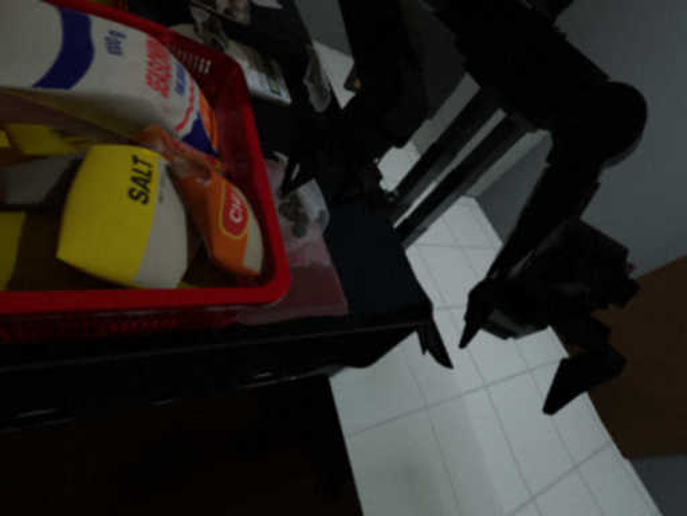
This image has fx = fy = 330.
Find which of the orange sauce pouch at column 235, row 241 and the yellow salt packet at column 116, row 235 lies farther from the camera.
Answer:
The orange sauce pouch.
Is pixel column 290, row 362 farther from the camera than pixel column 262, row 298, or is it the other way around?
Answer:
Pixel column 290, row 362.
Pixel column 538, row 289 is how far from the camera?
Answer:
34.6 centimetres.
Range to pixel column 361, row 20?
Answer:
39.7 centimetres.
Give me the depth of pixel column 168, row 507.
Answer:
34.4 centimetres.
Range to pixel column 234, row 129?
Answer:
45.0 centimetres.
